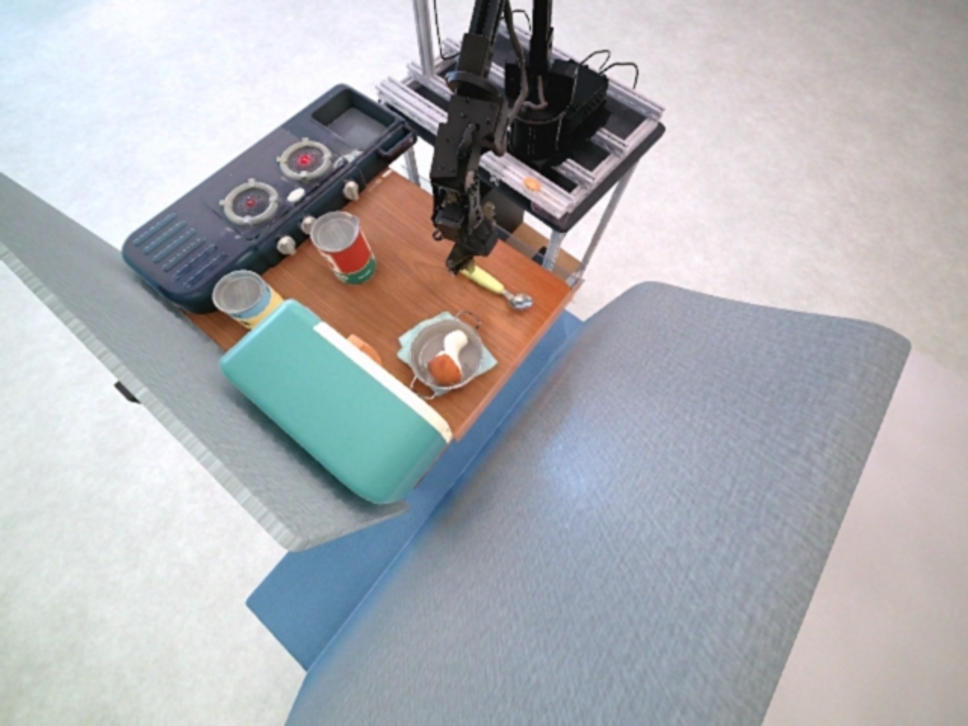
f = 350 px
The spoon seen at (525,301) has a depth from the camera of 52.6 cm.
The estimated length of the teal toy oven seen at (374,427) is 22.3 cm.
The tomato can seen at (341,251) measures 6.6 cm across.
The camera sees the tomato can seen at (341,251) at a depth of 47.0 cm.
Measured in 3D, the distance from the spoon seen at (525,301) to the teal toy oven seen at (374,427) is 30.3 cm.
